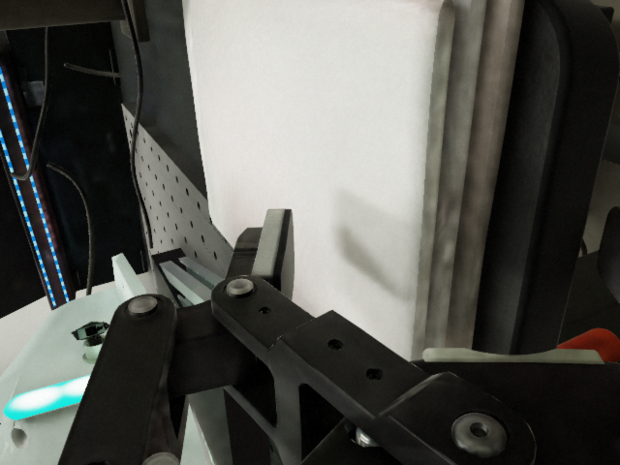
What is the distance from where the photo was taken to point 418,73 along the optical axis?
11.2cm

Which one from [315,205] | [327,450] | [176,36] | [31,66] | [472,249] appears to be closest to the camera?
[327,450]

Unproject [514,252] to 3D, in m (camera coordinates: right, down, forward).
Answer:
(0.051, 0.005, 0.139)

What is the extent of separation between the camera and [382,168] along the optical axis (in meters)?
0.132

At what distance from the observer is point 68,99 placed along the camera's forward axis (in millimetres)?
594

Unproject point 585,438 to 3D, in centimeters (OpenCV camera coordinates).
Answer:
(4.0, 3.0, 8.1)

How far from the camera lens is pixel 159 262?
0.443 metres

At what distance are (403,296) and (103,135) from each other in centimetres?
57.3

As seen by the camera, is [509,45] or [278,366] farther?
[509,45]

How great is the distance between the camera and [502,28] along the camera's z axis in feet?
0.379

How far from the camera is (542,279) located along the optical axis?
141 millimetres

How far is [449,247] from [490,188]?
1.7 cm

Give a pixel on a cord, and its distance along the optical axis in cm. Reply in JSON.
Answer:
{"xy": [135, 139], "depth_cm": 51.9}

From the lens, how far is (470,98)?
0.396ft

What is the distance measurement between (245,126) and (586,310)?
0.974 ft

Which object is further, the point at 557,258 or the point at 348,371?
the point at 557,258

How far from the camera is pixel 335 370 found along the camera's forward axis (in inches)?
3.38
